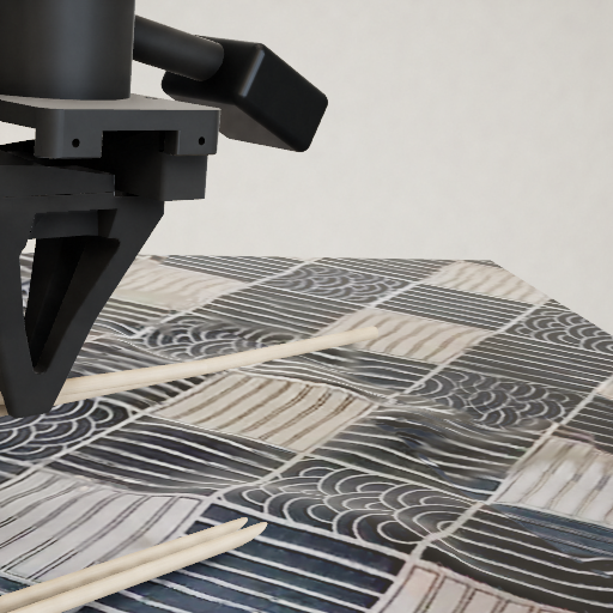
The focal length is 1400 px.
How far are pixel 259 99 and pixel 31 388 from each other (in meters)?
0.120

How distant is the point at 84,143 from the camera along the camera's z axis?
1.233 feet

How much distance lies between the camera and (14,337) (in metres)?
0.421

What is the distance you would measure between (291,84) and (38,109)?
123mm

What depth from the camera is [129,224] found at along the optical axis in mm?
427

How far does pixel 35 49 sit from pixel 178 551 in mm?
167

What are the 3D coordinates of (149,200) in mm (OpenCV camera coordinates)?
(-48, -32, 428)

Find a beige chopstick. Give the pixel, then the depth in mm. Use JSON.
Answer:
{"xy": [279, 351], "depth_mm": 527}

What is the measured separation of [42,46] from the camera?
1.286ft

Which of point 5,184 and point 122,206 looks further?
point 122,206

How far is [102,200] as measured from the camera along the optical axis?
41.5cm

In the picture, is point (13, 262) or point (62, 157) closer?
point (62, 157)

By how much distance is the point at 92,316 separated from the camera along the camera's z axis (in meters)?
0.440

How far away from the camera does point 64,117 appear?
369 mm

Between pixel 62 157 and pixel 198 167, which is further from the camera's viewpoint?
pixel 198 167

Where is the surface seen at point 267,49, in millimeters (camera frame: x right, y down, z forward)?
(-13, -84, 460)

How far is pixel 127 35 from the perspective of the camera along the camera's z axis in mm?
412
